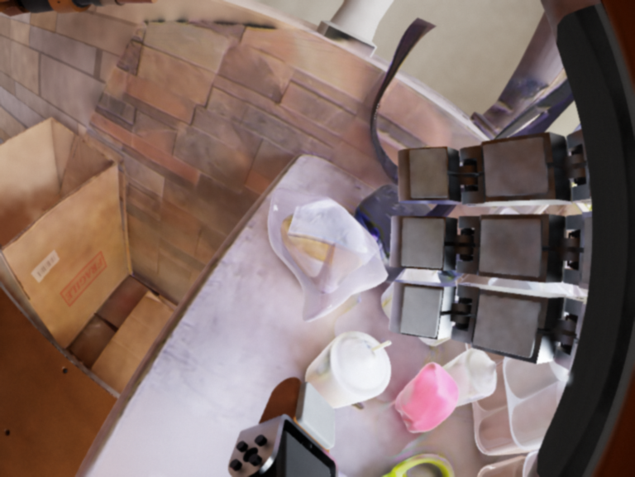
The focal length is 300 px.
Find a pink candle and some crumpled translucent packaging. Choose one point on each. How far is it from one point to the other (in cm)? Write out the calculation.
Pink candle: at (420, 400), depth: about 16.0 cm
Crumpled translucent packaging: at (312, 245), depth: about 20.1 cm
Difference in the image plane: about 11.6 cm
Depth difference = 20.1 - 16.0 = 4.1 cm
Distance = sqrt(difference in the image plane^2 + depth difference^2) = sqrt(11.6^2 + 4.1^2) = 12.3 cm
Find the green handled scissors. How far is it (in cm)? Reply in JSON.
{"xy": [441, 460], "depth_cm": 14.8}
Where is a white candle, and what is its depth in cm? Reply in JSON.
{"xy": [338, 378], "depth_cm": 13.5}
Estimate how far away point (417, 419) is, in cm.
15.8
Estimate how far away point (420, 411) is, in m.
0.156
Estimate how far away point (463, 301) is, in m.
0.147
